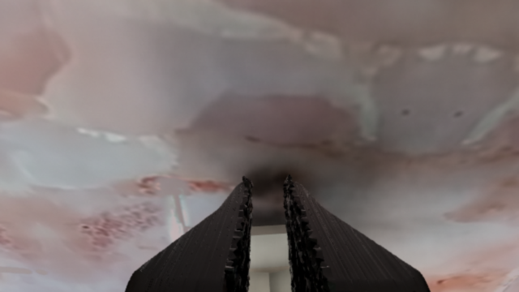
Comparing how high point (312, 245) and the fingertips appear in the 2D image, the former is lower.
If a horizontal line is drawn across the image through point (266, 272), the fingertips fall above it.
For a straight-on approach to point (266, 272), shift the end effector 0 cm left and 6 cm down.
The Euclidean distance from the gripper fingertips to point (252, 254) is 5 cm.
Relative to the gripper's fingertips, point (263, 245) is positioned 0 cm left, 4 cm down and 1 cm forward.
